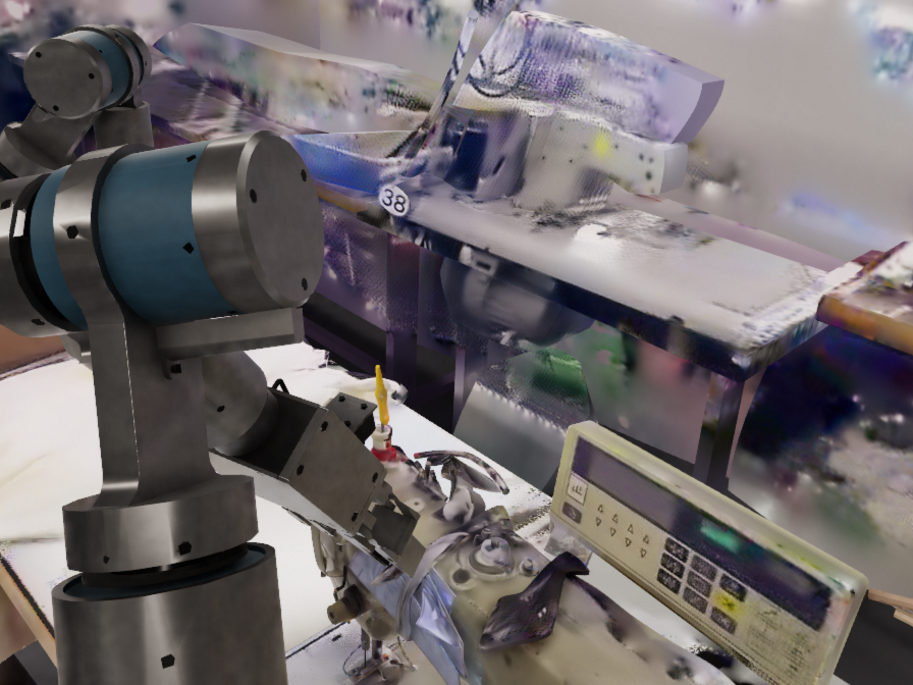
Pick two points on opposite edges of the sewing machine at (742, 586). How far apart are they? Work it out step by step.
True span ≈ 23.3 cm
Opposite edges: (556, 482), (844, 644)
Apparent span = sqrt((844 - 556)^2 + (644 - 482)^2) = 330 px
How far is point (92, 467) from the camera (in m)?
1.07
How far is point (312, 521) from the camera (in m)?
0.52
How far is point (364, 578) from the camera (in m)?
0.70
